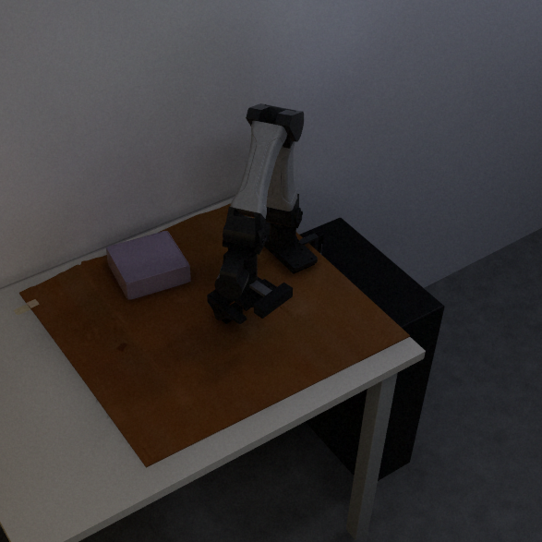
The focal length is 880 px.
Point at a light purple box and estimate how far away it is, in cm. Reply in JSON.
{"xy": [135, 260], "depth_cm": 200.9}
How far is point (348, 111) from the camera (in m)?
2.355
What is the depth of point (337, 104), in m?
2.314
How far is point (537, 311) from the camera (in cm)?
307.6
